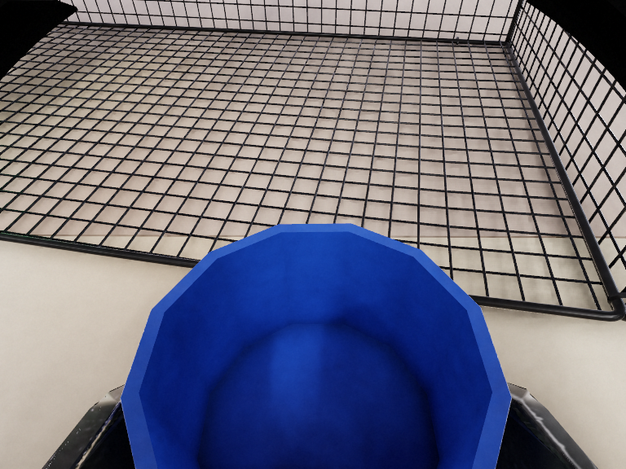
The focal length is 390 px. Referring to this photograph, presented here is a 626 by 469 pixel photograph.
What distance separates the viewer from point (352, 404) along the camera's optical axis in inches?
4.74

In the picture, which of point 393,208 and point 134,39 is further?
point 134,39

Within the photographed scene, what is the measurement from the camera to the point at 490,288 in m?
0.155

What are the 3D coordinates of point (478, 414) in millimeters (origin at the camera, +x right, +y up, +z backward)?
(34, -37, -80)

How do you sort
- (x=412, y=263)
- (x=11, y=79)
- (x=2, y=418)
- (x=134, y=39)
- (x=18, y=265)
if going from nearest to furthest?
1. (x=412, y=263)
2. (x=2, y=418)
3. (x=18, y=265)
4. (x=11, y=79)
5. (x=134, y=39)

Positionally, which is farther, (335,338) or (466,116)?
(466,116)

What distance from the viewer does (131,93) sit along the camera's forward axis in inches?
10.88

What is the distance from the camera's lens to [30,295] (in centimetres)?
15.8

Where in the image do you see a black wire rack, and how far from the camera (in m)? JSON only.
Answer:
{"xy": [606, 273], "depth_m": 0.146}

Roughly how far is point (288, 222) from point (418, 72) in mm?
184

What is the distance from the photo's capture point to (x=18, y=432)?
0.397 ft

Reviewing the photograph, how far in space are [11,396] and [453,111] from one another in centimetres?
26.5

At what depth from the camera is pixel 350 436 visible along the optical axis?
11.4 centimetres

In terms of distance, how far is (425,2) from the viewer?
0.410 m

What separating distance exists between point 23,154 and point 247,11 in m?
0.275

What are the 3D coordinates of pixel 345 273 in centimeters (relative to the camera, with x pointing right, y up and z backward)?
(1.0, -1.2, -11.9)

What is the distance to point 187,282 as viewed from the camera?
0.095m

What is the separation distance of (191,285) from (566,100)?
277 millimetres
